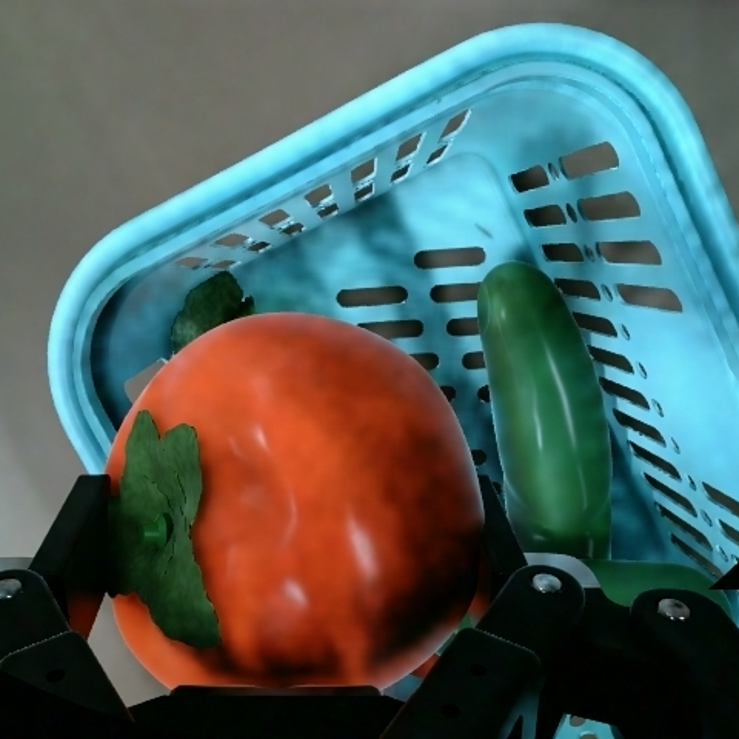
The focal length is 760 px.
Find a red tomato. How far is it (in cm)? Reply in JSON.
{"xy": [222, 525], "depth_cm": 13.5}
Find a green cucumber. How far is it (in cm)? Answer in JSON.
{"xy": [531, 314], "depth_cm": 32.2}
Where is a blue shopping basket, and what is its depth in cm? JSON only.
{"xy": [712, 407], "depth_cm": 24.7}
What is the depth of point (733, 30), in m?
0.338
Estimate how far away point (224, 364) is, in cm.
14.1
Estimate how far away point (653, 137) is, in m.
0.207
